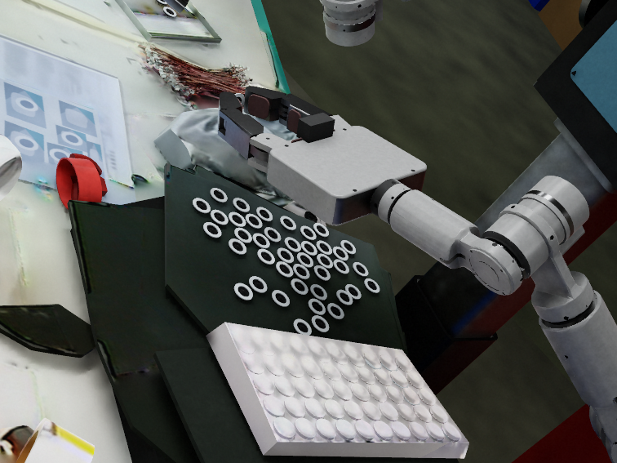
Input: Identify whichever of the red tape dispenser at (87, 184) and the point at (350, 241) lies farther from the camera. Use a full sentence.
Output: In this photo, of the red tape dispenser at (87, 184) and the point at (350, 241), the more distant one is the point at (350, 241).
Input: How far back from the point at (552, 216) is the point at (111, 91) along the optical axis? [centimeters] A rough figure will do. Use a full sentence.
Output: Compared with the point at (552, 216), the point at (111, 91) is farther from the lens by 47 cm.
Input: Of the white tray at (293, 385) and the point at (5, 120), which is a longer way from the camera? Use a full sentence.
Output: Comparing the white tray at (293, 385) with the point at (5, 120), the object at greater depth is the point at (5, 120).
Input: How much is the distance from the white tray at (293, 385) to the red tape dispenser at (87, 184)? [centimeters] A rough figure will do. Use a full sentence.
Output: As the crow flies, the white tray at (293, 385) to the red tape dispenser at (87, 184) is 38 cm.
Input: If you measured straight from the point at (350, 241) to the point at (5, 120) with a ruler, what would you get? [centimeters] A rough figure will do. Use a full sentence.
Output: From the point at (350, 241) to the point at (5, 120) it is 53 cm.
